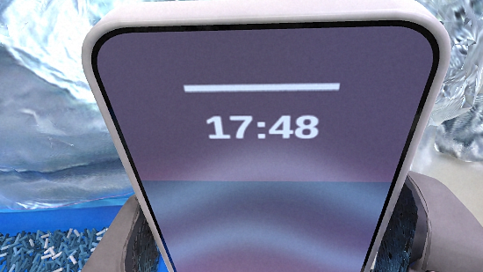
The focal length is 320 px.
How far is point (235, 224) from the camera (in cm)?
10.9
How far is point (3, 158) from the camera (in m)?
0.192
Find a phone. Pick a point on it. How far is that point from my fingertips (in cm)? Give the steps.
Where the fingertips would meet: pixel (265, 189), depth ≈ 13.2 cm
Phone: pixel (310, 144), depth ≈ 8.4 cm
Ahead = object depth − fingertip depth = 8.4 − 13.2 = -4.8 cm
Right of the fingertips ≈ 1.0 cm
Down from the fingertips ≈ -2.3 cm
Total distance = √(ahead² + right² + down²) = √((-4.8)² + 1.0² + (-2.3)²) = 5.4 cm
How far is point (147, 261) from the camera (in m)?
0.111
